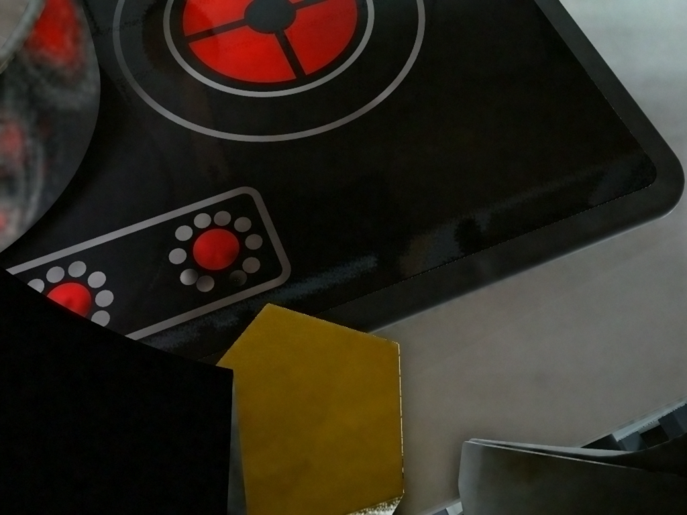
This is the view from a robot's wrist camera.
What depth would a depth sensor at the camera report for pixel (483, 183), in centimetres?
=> 17.2 centimetres
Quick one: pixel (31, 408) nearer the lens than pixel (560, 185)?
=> yes
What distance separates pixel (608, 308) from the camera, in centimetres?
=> 16.1 centimetres
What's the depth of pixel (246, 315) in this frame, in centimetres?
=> 15.7 centimetres
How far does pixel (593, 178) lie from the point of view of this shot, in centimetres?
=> 17.3 centimetres
